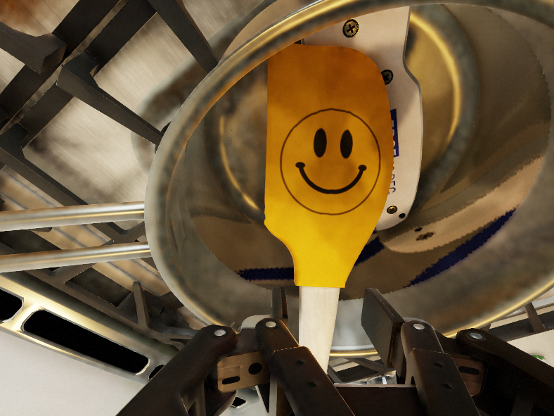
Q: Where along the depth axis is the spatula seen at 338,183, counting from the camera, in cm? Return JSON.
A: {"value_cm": 15.0}
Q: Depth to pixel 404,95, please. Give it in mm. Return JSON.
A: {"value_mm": 167}
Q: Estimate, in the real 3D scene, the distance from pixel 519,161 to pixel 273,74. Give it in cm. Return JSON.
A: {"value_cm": 12.4}
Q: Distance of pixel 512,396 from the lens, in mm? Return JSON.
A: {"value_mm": 102}
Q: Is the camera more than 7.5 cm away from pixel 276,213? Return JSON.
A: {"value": true}
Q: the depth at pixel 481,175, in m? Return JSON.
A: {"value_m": 0.182}
